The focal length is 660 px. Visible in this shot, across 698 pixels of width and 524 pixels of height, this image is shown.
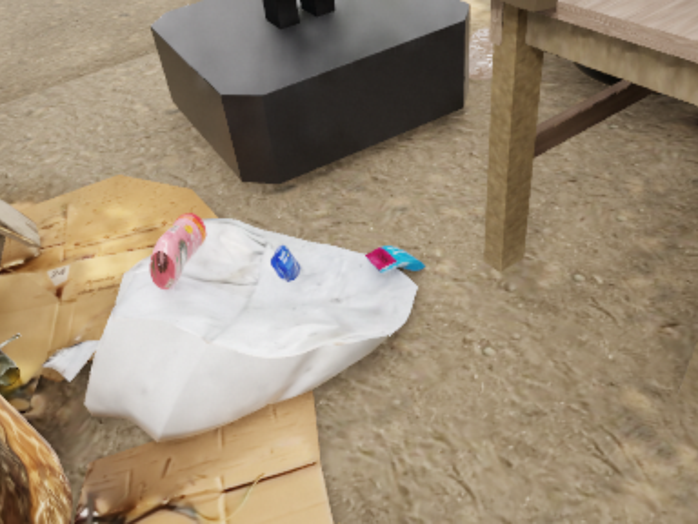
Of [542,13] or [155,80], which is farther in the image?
[155,80]

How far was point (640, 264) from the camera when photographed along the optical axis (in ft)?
3.849

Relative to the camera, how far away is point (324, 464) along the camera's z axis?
0.938 metres

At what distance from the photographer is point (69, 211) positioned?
1469 mm

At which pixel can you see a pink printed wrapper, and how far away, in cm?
(193, 231), 107.8 cm

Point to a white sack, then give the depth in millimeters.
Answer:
[239, 335], 939 millimeters

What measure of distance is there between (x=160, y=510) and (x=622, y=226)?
0.930m

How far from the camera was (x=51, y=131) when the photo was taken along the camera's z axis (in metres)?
1.782

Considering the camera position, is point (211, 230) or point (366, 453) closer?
point (366, 453)

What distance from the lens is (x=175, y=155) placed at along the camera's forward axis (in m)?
1.614

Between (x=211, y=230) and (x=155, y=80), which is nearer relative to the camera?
(x=211, y=230)

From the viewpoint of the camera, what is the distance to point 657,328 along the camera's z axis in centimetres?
106.6

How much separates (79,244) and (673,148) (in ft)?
4.120

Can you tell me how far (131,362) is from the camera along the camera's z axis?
95.4 centimetres

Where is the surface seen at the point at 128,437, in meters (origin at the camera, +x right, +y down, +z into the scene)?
(-0.340, 0.270, 1.001)

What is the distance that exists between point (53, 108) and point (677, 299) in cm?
167.7

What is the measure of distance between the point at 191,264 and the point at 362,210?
0.384 metres

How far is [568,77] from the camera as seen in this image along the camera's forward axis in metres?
1.686

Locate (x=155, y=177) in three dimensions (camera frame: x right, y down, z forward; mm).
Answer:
(-460, -201, 1549)
